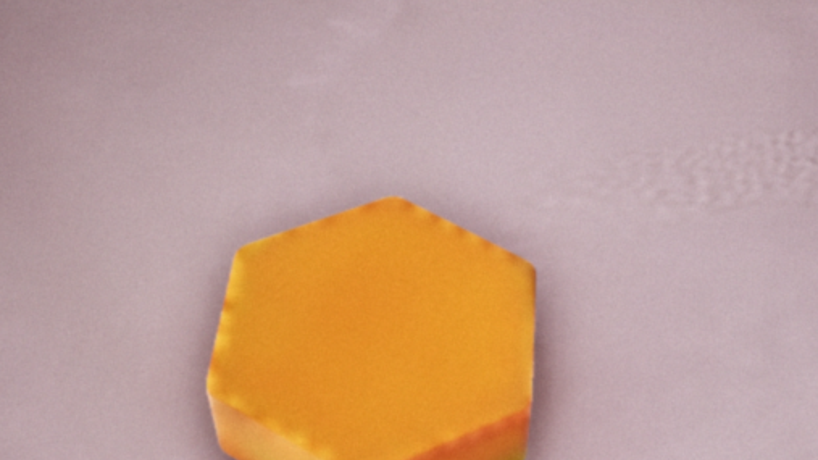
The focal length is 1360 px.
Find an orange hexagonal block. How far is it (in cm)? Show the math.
Location: (368, 347)
Opposite edges: (211, 357), (532, 370)
Size in the image = √((532 − 211)² + (370 − 357)²) = 321 px
Real size ≈ 4.6 cm
Depth = focal length × real size ÷ size in the image = 1360 × 4.6 ÷ 321 = 19.5 cm
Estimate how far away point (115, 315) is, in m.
0.22
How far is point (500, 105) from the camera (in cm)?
25.6
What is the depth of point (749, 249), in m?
0.24
